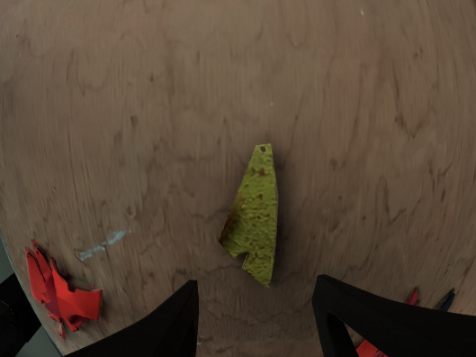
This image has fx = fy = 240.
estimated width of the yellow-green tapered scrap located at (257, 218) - 2.3 centimeters
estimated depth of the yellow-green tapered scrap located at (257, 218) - 11.3 centimeters
